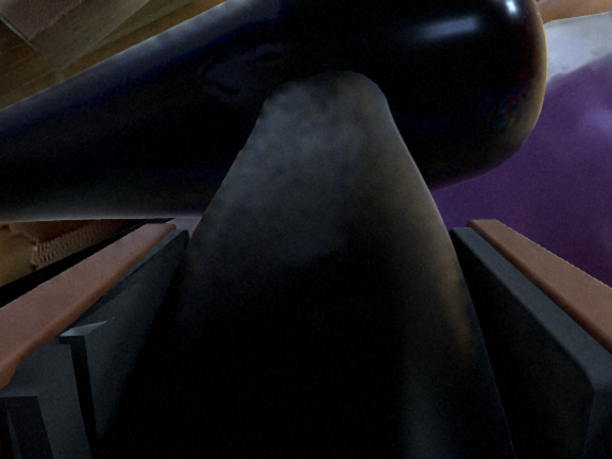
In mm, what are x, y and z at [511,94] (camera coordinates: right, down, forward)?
(65, -43, 132)

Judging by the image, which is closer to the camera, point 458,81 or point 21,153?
point 458,81

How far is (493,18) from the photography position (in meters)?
0.126

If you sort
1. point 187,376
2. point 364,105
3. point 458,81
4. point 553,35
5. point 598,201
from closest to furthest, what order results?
point 187,376 < point 364,105 < point 458,81 < point 598,201 < point 553,35

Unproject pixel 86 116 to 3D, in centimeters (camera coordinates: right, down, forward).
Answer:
(-7.7, -4.0, 15.9)

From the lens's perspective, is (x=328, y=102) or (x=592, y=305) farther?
(x=328, y=102)

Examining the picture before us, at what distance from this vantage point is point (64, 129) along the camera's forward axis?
0.535ft

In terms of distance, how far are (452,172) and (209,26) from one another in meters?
0.097

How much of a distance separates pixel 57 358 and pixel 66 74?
416 millimetres

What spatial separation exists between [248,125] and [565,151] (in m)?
0.283

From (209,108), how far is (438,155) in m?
0.077

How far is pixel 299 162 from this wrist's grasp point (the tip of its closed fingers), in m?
0.023

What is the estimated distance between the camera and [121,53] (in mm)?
167

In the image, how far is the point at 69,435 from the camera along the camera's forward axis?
33mm

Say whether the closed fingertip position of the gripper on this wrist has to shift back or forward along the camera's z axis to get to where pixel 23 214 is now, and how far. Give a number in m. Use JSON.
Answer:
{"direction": "forward", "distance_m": 0.123}

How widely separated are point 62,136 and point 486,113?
0.148 m

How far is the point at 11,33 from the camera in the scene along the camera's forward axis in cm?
31.1

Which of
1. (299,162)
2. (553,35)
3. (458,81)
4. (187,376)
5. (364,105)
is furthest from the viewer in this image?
(553,35)

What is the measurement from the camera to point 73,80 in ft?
0.556

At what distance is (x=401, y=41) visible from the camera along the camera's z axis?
128 mm

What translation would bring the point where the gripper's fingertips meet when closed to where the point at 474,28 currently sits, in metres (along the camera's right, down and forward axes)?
(0.048, -0.072, 0.060)

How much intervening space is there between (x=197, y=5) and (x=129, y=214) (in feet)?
0.937

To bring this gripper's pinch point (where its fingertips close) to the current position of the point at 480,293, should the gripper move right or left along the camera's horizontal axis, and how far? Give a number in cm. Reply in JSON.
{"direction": "right", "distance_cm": 1.7}

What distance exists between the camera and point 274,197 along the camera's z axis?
0.188 ft

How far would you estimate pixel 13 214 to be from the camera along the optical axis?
0.623 feet

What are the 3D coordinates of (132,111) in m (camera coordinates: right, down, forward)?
(-0.059, -0.040, 0.153)

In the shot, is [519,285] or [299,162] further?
[299,162]
